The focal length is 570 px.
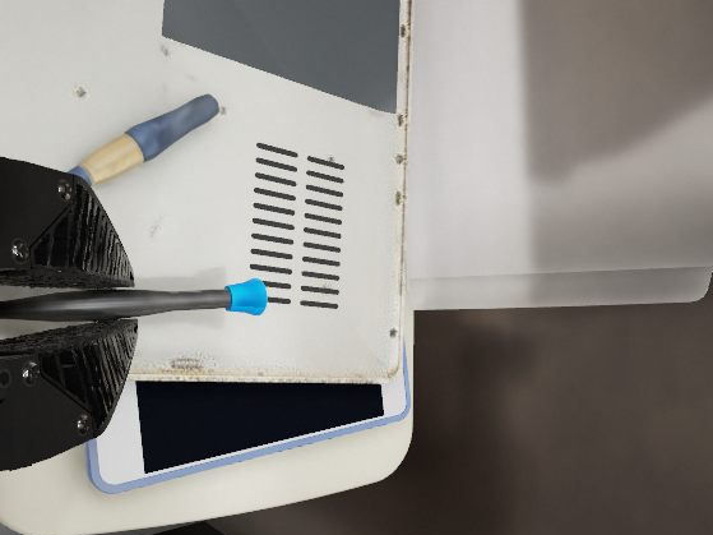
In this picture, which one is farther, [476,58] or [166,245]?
[476,58]

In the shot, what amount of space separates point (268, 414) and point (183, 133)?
0.415ft

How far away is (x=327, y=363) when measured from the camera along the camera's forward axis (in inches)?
10.54

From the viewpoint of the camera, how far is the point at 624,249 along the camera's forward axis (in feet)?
0.86

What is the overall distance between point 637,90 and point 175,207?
21.1 cm

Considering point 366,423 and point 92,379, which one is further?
point 366,423

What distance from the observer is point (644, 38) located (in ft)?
0.88

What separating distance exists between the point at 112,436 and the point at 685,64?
0.28m

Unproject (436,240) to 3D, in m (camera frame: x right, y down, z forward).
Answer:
(0.043, -0.014, 0.310)

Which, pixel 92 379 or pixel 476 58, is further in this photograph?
pixel 476 58

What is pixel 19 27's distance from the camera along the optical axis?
0.680ft

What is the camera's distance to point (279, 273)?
0.854ft

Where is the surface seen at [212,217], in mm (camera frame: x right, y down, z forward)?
(-63, -21, 244)

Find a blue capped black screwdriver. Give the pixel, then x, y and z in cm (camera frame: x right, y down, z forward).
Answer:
(37, 307), at (-9.8, 1.2, 16.9)

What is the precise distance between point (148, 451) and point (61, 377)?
10.2cm

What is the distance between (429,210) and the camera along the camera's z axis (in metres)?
0.31

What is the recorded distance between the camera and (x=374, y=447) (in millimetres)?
294

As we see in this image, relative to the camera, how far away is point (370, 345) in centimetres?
28.6
